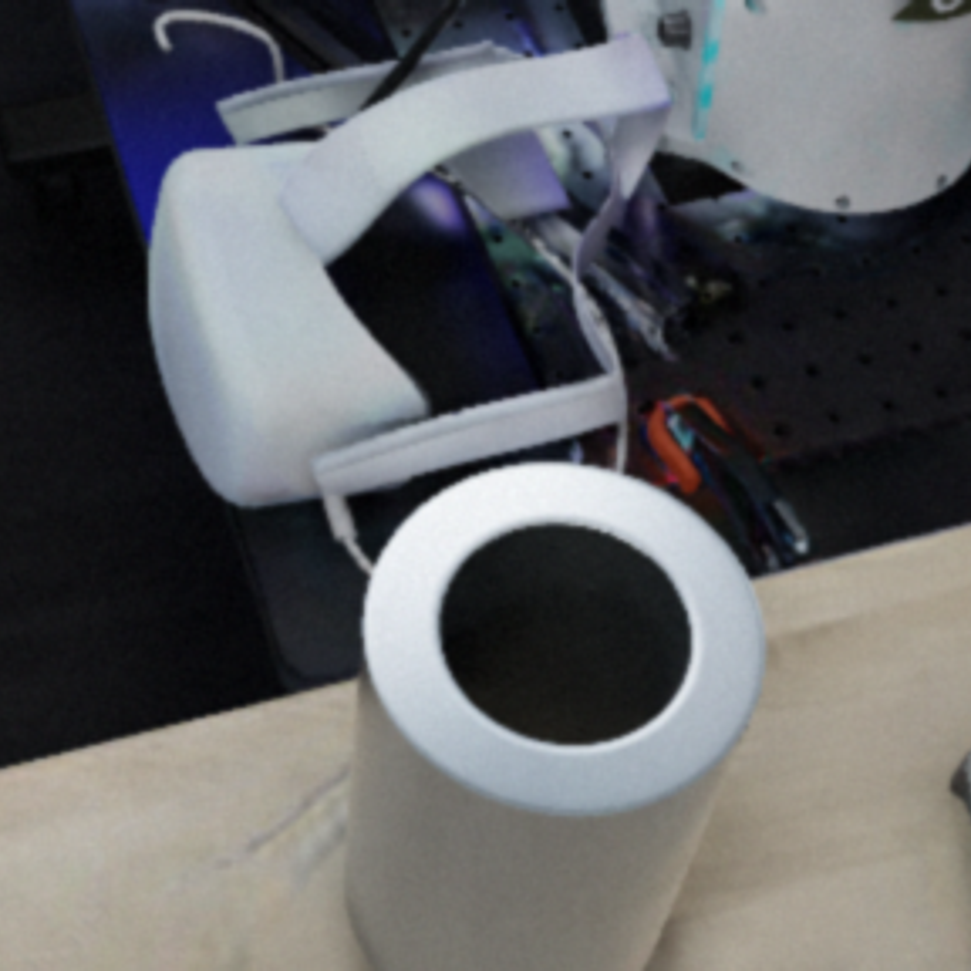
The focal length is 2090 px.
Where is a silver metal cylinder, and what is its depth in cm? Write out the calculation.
Location: (642, 659)
Edge pixels: (357, 707), (741, 738)
Apparent size = sqrt((741 - 357)^2 + (738 - 707)^2) = 385 px
Real size ≈ 9.4 cm
Depth = focal length * real size / apparent size = 2090 * 9.4 / 385 = 51.0 cm
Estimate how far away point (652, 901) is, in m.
0.562
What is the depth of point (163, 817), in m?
0.642
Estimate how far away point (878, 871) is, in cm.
65.8
